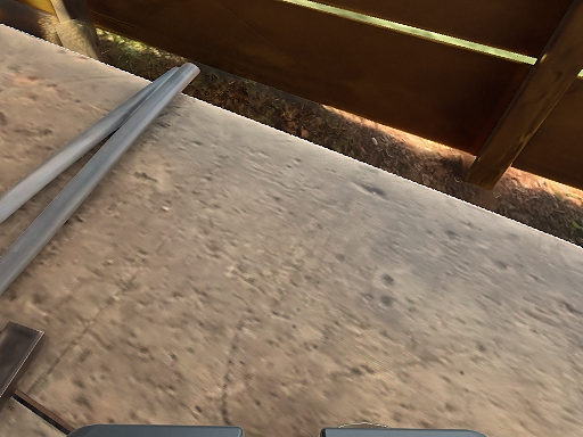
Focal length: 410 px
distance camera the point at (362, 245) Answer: 350 millimeters
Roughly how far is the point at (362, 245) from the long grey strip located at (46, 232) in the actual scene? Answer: 262 millimeters
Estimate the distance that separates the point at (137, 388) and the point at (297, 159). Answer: 246 millimeters
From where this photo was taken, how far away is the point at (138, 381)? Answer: 277 millimeters
